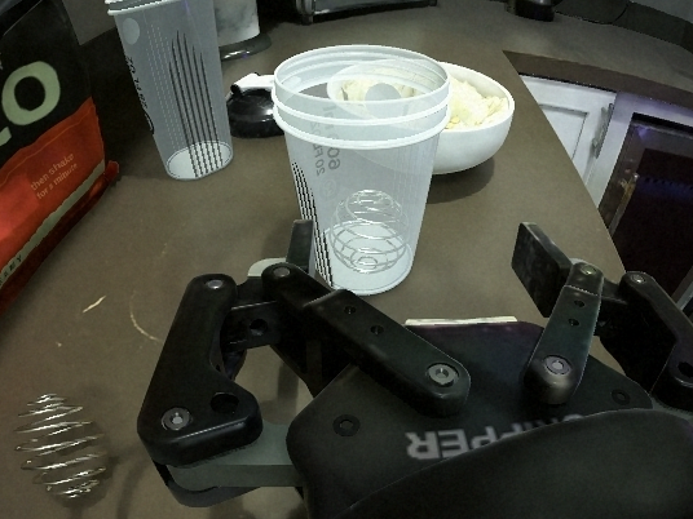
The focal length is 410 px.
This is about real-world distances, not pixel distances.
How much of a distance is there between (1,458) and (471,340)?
26.8cm

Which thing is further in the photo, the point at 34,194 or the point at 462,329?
the point at 34,194

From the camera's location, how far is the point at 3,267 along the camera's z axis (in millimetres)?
229

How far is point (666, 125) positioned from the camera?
0.720m

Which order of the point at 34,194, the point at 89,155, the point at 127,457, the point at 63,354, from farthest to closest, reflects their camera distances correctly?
the point at 89,155 → the point at 34,194 → the point at 63,354 → the point at 127,457

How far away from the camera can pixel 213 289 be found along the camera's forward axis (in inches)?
4.15

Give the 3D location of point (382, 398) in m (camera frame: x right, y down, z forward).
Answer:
(0.007, 0.027, 0.078)

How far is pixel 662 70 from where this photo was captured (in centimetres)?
68.6

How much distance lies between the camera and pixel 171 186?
1.144 feet

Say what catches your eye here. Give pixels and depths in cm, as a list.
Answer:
- steel electric kettle (541, 10): 87.1 cm
- tall clear shaker cup (164, 47): 25.7 cm
- white bowl (459, 149): 28.2 cm
- translucent plastic cup (370, 129): 16.5 cm
- silver wire whisk ball (76, 421): 15.1 cm

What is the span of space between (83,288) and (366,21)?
786mm

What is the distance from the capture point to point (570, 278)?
0.369 ft

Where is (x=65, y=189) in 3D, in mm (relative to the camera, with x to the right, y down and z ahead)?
(-235, -58, 282)

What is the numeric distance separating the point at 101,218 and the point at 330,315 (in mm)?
318

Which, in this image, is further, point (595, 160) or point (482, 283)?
point (595, 160)

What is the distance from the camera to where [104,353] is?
224 millimetres

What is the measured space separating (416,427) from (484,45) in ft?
2.512

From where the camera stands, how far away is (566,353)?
7.8cm
